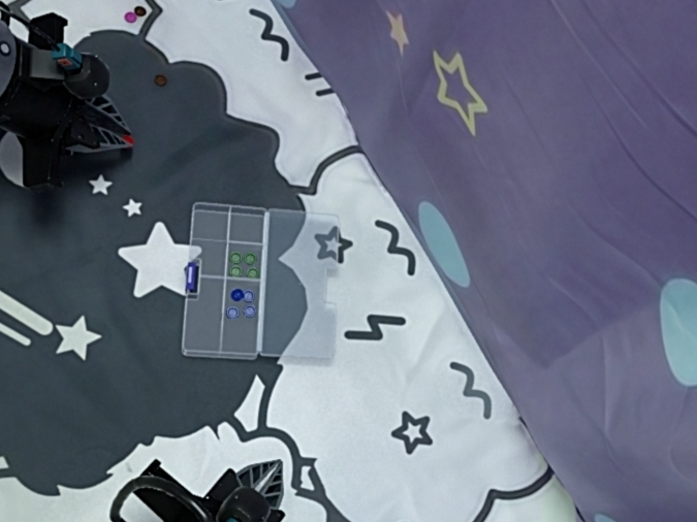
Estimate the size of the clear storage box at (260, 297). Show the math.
Real size ≈ 12.9 cm
Opposite edges: (257, 354), (266, 209)
Apparent size = √((266 − 257)² + (354 − 209)²) = 145 px
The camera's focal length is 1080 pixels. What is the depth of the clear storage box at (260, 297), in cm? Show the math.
Distance from the camera = focal length × real size ÷ apparent size = 1080 × 12.9 ÷ 145 = 96.1 cm
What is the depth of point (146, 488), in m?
0.758
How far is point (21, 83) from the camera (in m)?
0.782
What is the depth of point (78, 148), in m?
0.874
